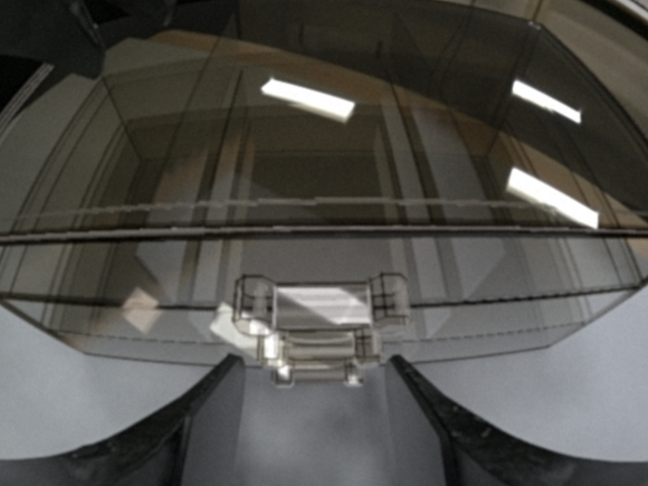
Q1. how much behind the smoky clear drawer box seen at (180,199) is pixel (79,353)
A1. 8.0 cm behind.

Q2. what is distance of pixel (243,372) to the camera
A2. Somewhere near 12.2 cm.

Q3. What's the depth to pixel (579,435)?
A3. 12.2 cm or so.

Q4. Is pixel (254,447) less than 5 cm out from the lens?
A4. no

Q5. Estimate the camera's range to pixel (165,438).
A5. Approximately 6.1 cm.

Q6. Give me the depth of pixel (585,365).
A6. It's 14.2 cm away.

